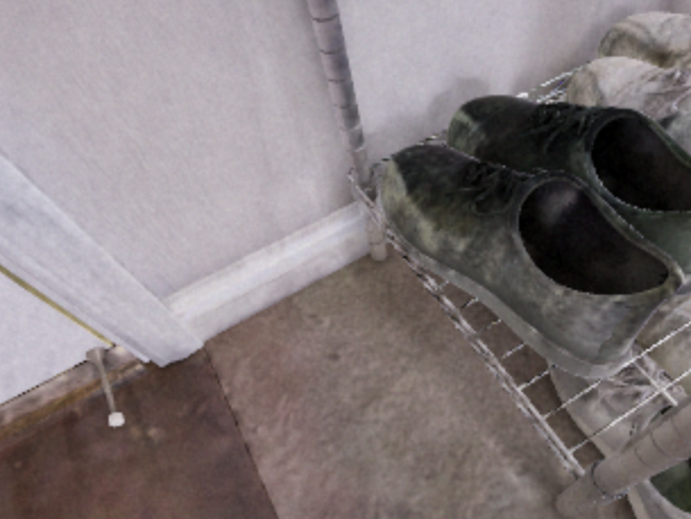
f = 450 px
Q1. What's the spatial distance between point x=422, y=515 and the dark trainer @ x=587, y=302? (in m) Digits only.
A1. 0.28

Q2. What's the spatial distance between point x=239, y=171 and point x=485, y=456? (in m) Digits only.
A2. 0.39

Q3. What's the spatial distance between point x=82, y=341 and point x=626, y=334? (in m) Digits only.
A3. 0.55

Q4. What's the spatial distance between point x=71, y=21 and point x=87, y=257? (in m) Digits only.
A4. 0.20

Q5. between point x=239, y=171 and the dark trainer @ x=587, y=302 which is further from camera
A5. point x=239, y=171

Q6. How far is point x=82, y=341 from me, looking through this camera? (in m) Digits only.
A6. 0.54

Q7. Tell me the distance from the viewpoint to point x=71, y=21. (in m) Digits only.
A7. 0.36

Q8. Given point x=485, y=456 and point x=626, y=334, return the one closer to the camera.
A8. point x=626, y=334

